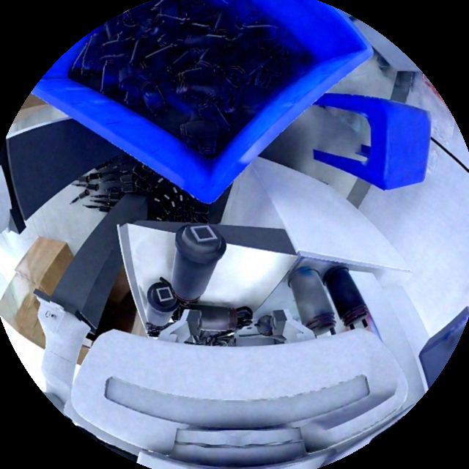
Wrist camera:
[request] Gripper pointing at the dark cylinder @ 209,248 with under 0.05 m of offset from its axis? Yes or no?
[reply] no
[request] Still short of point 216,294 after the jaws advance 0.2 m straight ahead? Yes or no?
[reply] no
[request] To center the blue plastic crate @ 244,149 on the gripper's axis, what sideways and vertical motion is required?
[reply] right 0.014 m, then up 0.175 m
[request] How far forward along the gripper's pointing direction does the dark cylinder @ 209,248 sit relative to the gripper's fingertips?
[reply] 0.007 m
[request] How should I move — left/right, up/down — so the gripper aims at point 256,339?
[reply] right 0.057 m, then down 0.258 m
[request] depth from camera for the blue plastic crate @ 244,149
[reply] 0.252 m
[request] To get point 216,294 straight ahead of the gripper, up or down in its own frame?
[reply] down
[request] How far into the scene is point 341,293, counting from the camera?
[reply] 0.184 m
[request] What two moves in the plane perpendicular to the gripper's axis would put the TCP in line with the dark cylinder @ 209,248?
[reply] left 0.022 m, then up 0.063 m
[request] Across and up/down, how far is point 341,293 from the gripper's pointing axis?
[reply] right 0.137 m, then down 0.014 m
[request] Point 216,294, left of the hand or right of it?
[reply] left
